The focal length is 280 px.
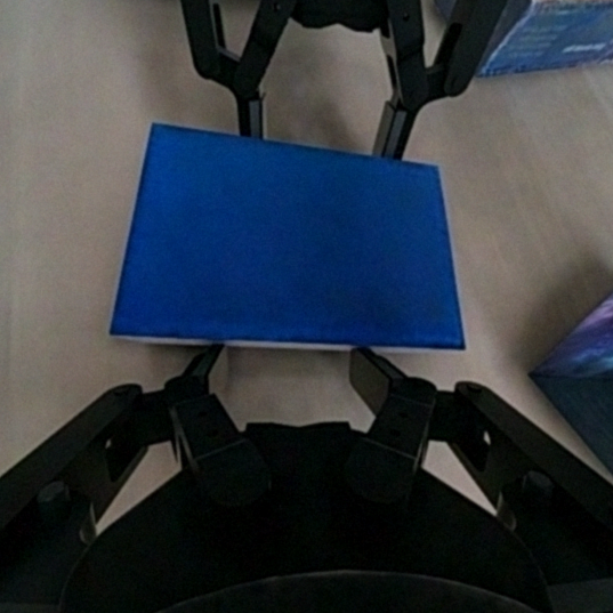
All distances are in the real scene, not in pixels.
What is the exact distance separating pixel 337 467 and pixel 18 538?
0.215 ft

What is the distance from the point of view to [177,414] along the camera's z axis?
0.246 feet

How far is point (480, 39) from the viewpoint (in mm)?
125

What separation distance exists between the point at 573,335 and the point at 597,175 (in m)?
0.154

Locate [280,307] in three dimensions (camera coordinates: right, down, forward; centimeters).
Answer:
(-1.3, 0.0, 12.3)

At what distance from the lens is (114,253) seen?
154 millimetres

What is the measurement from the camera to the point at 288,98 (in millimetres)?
204

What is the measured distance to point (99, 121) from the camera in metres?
0.170

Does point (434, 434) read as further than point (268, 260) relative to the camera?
No

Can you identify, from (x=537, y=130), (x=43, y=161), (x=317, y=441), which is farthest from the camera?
(x=537, y=130)

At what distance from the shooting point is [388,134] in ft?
0.499

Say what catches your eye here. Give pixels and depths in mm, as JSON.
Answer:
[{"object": "blue box", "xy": [353, 231], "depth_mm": 140}]

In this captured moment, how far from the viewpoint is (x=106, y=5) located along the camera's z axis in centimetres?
19.2

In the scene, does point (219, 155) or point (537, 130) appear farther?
point (537, 130)

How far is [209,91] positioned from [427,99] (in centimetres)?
14.7

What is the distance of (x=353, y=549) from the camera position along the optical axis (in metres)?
0.051

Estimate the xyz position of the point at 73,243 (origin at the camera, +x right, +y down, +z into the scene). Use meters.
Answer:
(-0.134, -0.036, 0.150)

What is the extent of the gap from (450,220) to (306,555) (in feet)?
0.706
